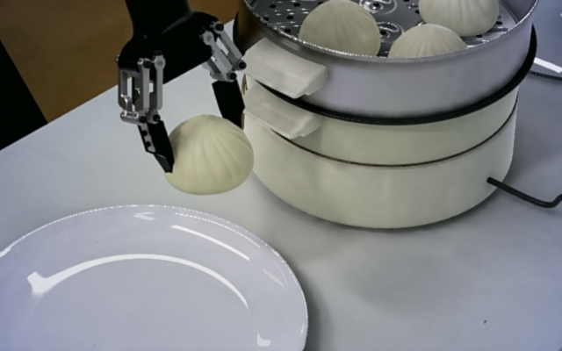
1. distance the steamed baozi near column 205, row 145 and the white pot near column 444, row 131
1 ft
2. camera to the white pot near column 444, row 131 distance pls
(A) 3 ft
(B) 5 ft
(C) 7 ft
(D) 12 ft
B
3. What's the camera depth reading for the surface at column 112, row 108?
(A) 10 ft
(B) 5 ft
B
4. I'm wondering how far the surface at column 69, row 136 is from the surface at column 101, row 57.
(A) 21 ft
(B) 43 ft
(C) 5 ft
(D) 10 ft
C
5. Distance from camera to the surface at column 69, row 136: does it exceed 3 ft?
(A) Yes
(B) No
A
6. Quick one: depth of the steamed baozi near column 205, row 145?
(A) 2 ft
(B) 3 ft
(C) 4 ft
C
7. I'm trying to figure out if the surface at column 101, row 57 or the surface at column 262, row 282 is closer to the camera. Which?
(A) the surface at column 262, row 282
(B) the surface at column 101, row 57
A
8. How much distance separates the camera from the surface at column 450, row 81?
5 ft
